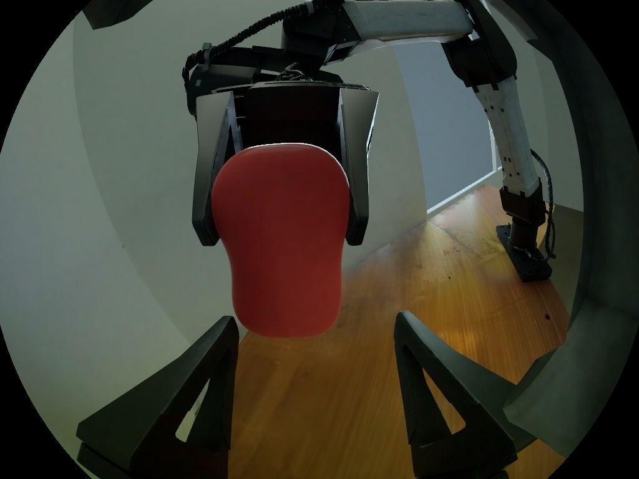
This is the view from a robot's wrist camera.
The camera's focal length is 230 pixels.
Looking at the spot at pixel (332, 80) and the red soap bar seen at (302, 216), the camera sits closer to the red soap bar seen at (302, 216).
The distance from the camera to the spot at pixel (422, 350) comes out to 3 inches.
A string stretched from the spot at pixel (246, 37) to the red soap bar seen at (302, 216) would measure 7 inches.
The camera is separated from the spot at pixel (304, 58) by 6 inches.
